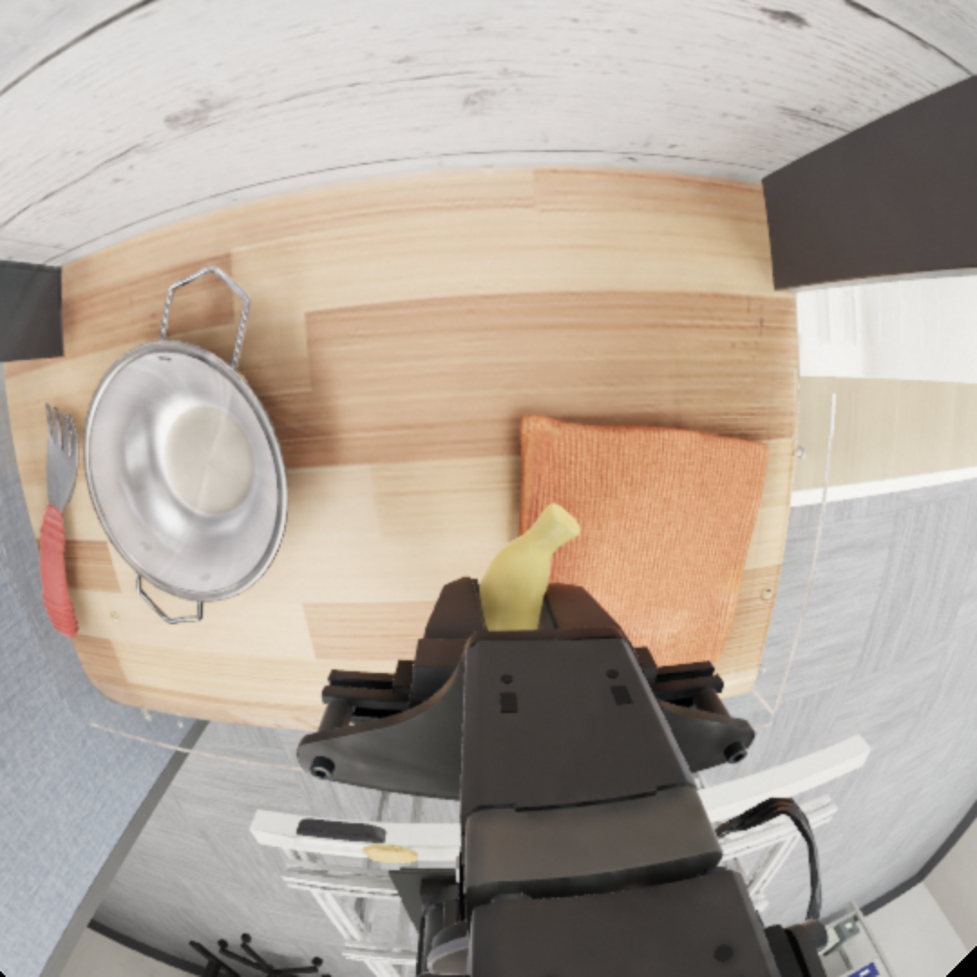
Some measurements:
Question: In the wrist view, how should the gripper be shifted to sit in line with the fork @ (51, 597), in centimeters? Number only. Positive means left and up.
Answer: 24.4, -3.4

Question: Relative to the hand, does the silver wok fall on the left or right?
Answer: left

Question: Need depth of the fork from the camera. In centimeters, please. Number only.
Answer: 18.3

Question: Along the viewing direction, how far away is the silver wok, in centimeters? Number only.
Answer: 17.9

